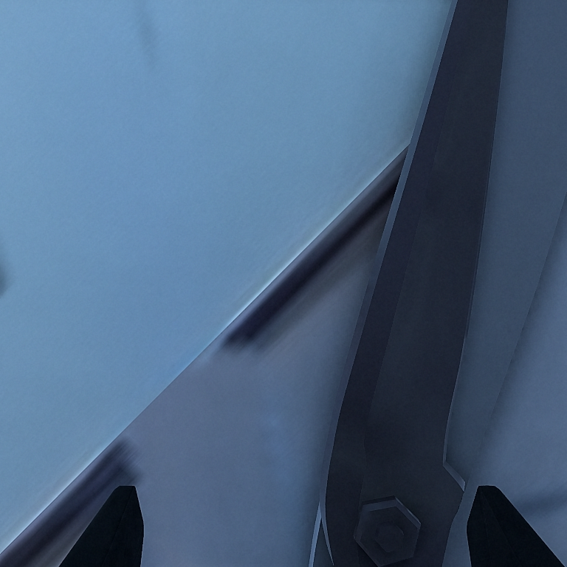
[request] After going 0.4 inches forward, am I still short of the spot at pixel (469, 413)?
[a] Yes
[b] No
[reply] [a]
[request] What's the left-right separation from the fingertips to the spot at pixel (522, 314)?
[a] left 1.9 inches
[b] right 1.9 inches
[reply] [b]
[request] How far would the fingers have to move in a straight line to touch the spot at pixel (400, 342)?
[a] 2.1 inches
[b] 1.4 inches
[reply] [b]
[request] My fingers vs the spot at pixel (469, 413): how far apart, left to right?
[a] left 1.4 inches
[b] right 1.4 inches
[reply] [b]
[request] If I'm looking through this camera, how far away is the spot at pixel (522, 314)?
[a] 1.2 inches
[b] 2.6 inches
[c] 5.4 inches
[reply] [c]
